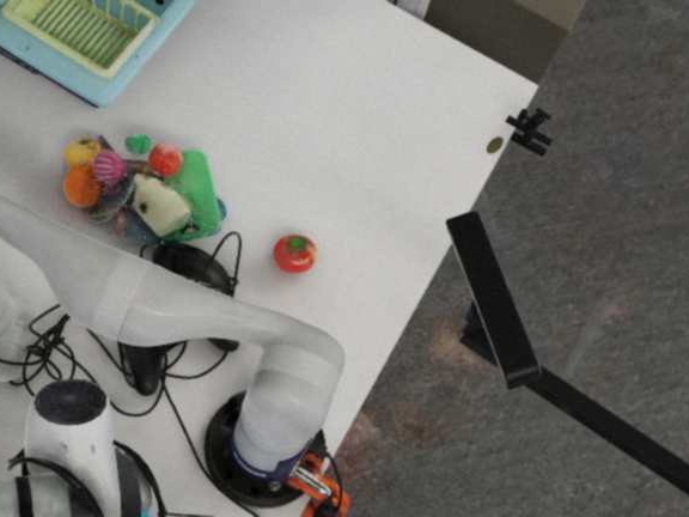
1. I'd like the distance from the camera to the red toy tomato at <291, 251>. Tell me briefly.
It's about 169 cm away.
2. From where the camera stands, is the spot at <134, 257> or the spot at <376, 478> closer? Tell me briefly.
The spot at <134, 257>, by the look of it.
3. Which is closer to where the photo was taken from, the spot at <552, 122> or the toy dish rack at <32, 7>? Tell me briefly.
It's the toy dish rack at <32, 7>.
